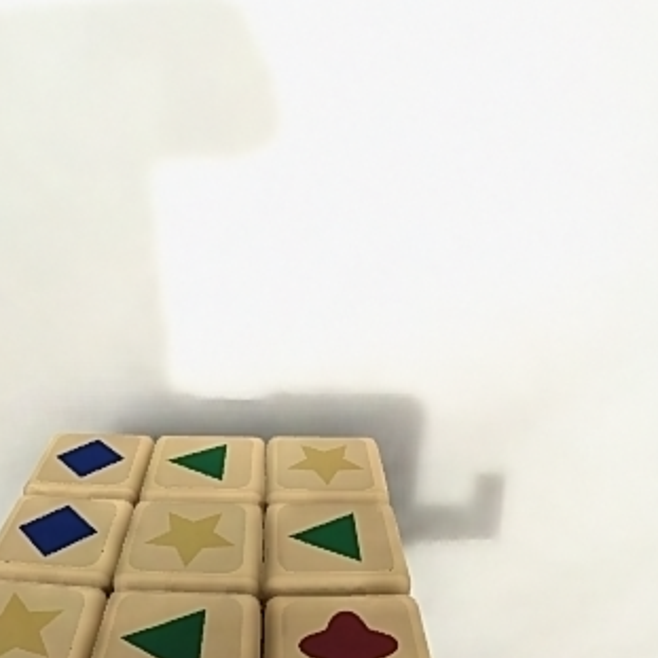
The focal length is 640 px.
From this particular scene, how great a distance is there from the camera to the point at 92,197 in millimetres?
107

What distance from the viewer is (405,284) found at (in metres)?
0.117

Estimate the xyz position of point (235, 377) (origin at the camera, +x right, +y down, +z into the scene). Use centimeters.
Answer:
(-1.8, 0.9, 12.0)

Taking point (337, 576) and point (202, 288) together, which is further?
point (202, 288)

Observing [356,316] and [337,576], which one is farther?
[356,316]

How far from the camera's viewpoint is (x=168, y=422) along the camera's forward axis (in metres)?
0.122

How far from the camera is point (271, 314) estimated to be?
0.383 feet

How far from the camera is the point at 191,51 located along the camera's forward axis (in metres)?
0.100

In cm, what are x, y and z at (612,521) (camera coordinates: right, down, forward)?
(6.9, 4.5, 14.0)

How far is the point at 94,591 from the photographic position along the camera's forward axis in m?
0.070

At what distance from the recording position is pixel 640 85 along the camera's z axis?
107mm

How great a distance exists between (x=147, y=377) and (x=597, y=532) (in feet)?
0.359

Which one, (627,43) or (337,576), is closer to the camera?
(337,576)

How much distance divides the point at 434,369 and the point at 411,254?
0.023 m

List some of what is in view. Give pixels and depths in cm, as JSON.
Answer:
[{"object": "multicoloured cube", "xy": [216, 633], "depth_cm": 6.5}]

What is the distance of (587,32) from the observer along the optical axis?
0.104 metres

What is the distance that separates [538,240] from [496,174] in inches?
0.59

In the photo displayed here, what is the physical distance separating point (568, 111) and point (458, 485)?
0.079 metres
